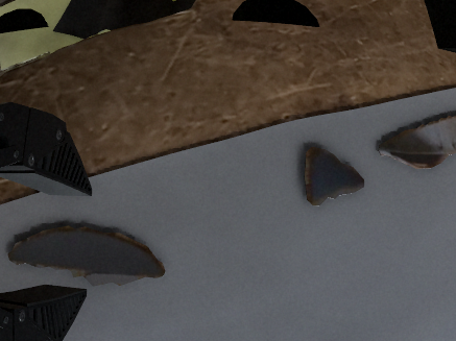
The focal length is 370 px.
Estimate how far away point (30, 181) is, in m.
0.165
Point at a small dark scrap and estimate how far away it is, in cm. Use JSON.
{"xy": [319, 166], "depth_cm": 25.0}
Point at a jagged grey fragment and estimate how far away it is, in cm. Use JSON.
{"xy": [433, 136], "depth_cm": 25.2}
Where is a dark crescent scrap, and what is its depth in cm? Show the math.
Position in the image: (99, 249)
Edge pixels: (84, 277), (93, 229)
Apparent size = sqrt((93 - 84)^2 + (277 - 229)^2) = 49 px
Real size: about 3.4 cm
Depth = focal length * real size / apparent size = 370 * 3.4 / 49 = 25.7 cm
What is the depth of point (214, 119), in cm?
26.2
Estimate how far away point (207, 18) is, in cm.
27.4
